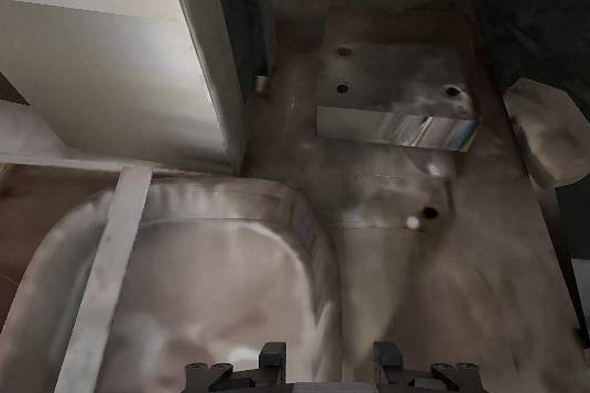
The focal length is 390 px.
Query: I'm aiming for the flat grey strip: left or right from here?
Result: Left, no doubt.
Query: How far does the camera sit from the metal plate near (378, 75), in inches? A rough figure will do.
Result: Roughly 11 inches from the viewpoint.
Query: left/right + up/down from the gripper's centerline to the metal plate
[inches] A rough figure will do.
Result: Move the gripper 2 inches right and 6 inches up.
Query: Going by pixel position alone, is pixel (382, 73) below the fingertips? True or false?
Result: False.
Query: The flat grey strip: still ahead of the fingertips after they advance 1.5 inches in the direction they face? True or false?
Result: False
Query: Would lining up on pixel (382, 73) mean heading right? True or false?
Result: True
